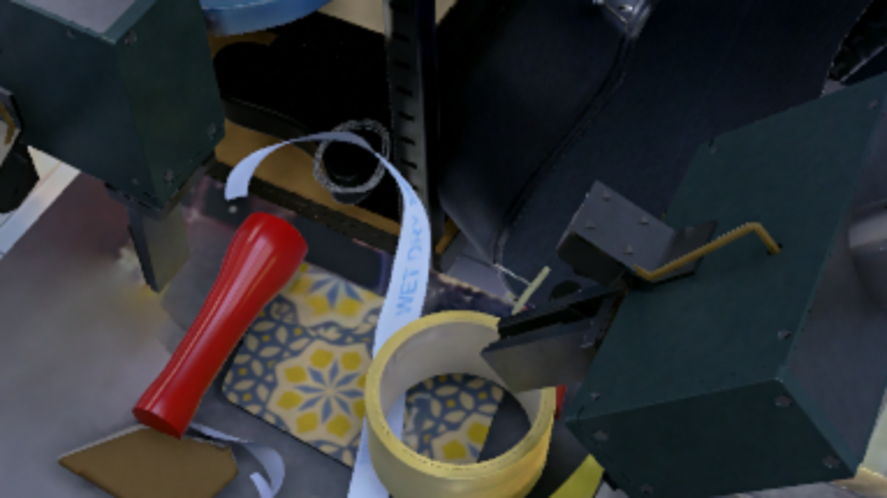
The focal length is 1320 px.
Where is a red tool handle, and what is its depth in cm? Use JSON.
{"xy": [265, 258], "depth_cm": 68.5}
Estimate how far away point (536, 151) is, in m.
1.418
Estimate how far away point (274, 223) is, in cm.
69.3
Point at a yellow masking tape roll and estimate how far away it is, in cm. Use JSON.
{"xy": [418, 485], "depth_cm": 60.1}
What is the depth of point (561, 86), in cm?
140.4
